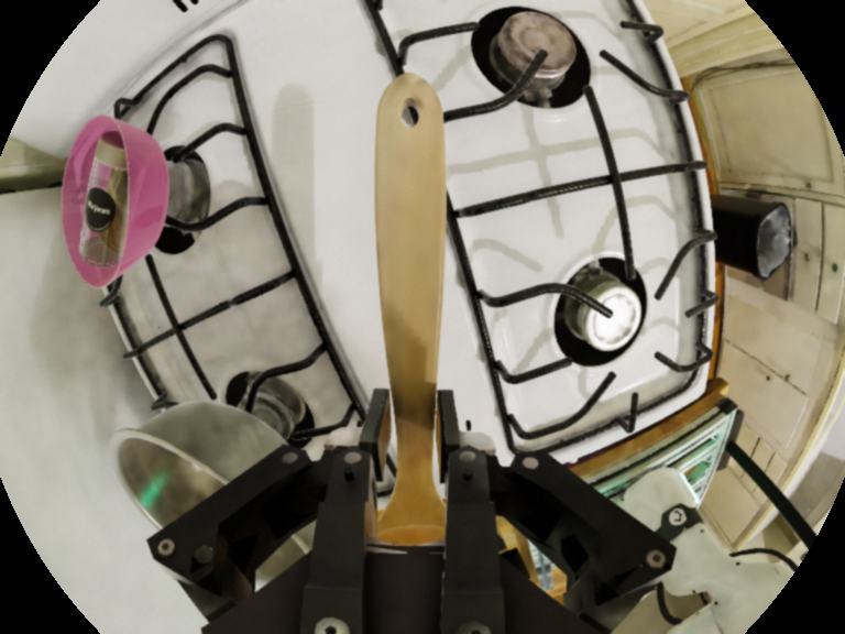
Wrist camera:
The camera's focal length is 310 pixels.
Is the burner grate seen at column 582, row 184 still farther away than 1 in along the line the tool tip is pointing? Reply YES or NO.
YES.
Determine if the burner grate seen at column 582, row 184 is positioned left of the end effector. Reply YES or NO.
NO.
